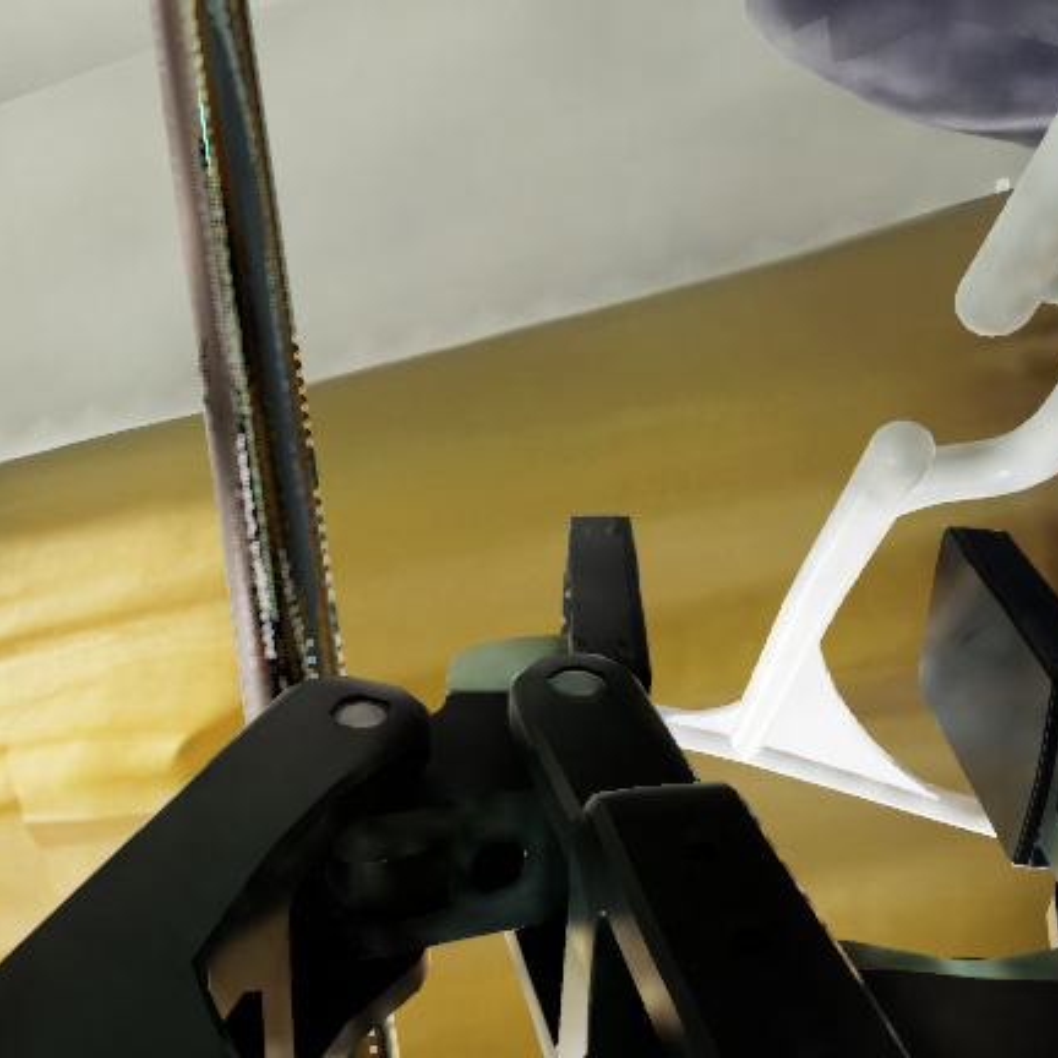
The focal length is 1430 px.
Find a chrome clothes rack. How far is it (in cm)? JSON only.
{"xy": [206, 135], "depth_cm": 27.6}
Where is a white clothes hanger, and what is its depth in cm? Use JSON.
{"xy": [797, 716], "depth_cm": 22.6}
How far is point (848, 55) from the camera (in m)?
0.26
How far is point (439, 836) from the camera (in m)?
0.12
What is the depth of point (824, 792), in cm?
121.0
